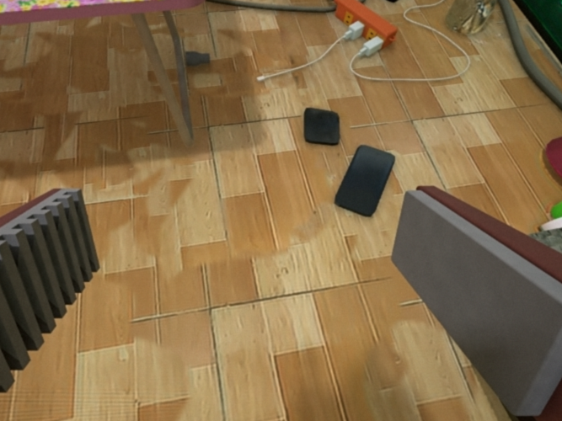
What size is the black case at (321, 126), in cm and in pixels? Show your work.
Physical size ≈ 7.8 cm
Edge pixels: (303, 126), (339, 126)
Size in pixels = 339 - 303 = 36 px
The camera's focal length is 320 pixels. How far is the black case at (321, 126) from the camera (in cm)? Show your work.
Depth = focal length · physical size / size in pixels = 320 · 7.8 / 36 = 69.3 cm
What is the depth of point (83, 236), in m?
0.071
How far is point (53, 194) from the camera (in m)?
0.067
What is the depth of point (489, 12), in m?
0.800
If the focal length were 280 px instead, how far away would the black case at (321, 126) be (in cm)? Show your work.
Depth = focal length · physical size / size in pixels = 280 · 7.8 / 36 = 60.7 cm
